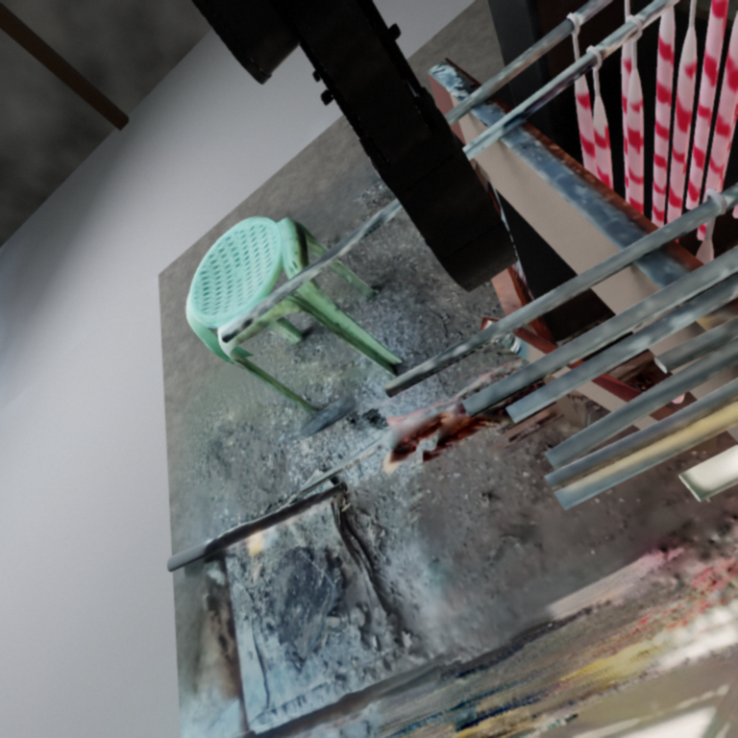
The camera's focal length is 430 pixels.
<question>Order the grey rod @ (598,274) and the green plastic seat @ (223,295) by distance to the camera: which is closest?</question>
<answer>the grey rod</answer>
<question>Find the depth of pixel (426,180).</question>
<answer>5.5 in</answer>
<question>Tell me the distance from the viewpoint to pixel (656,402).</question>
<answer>8.1 in</answer>
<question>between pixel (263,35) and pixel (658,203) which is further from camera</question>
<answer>pixel (658,203)</answer>
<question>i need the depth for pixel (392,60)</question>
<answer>5.4 in</answer>
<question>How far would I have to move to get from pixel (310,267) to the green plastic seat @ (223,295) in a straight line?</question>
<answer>23.6 in</answer>
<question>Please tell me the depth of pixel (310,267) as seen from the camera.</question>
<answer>14.9 in</answer>
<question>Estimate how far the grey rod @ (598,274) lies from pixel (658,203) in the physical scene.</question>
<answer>15.5 in</answer>
